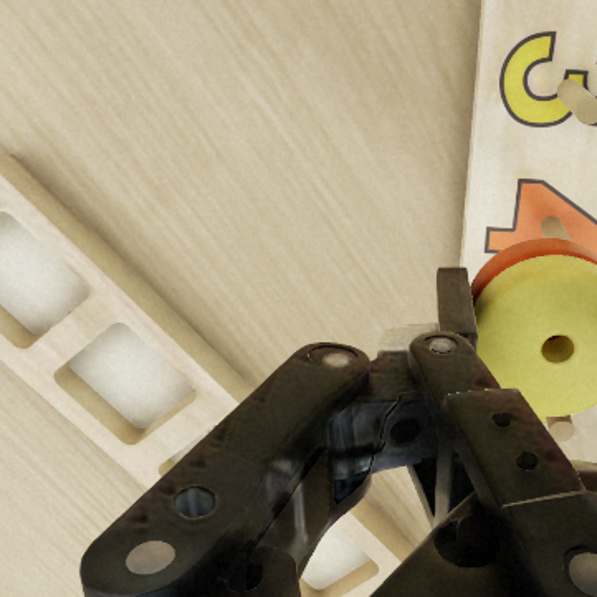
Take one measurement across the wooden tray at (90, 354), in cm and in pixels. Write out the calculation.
True size ≈ 5.6 cm
Opposite edges: (21, 377), (129, 266)
Size in pixels = sqrt((129 - 21)^2 + (377 - 266)^2) = 155 px
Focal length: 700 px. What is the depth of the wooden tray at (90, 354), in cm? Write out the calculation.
Distance from the camera = focal length * true size / size in pixels = 700 * 5.6 / 155 = 25.3 cm
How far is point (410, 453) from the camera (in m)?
0.123
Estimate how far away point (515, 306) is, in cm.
14.7
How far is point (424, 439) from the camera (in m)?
0.123
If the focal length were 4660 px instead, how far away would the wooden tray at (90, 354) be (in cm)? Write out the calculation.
Distance from the camera = focal length * true size / size in pixels = 4660 * 5.6 / 155 = 168.4 cm
